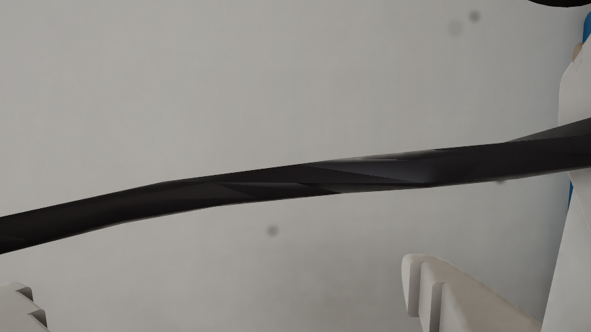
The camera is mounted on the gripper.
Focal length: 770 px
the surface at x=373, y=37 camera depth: 23cm.
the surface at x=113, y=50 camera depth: 22cm.
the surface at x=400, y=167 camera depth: 6cm.
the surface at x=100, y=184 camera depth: 22cm.
